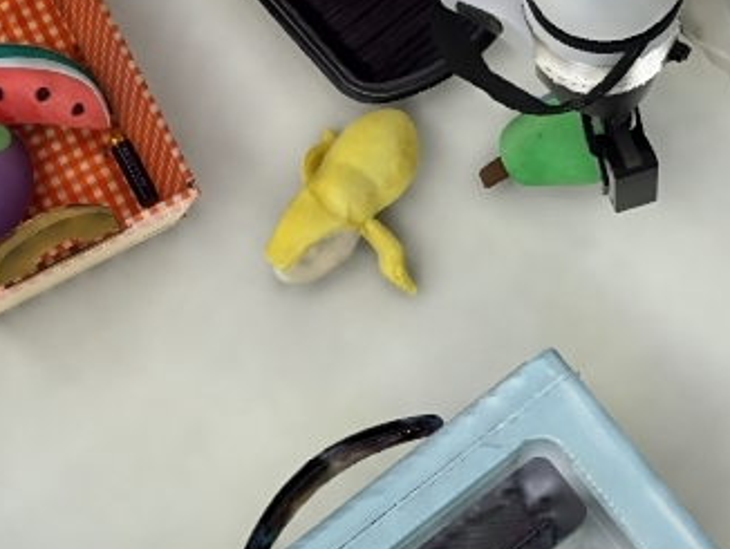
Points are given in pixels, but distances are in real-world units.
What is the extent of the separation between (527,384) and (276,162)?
32.2 centimetres

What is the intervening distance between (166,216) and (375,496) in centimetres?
27.9

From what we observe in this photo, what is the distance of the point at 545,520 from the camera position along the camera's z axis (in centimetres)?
126.2

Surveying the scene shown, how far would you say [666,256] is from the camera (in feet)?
4.404

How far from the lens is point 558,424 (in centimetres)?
111.3

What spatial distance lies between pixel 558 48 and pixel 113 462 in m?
0.418

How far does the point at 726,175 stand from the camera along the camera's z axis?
1352 mm

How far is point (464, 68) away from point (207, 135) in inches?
10.84

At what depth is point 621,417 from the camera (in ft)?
4.326

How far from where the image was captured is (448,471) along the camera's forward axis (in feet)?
3.649

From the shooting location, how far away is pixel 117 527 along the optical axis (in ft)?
4.360

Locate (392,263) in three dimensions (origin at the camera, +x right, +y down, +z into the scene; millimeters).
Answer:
(18, -7, 1326)

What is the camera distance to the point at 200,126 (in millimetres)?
1391

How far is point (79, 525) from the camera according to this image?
1.331 meters

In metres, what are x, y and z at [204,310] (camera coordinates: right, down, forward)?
(-0.101, 0.023, 1.359)

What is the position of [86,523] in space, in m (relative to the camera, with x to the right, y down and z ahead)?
(-0.171, 0.153, 1.331)
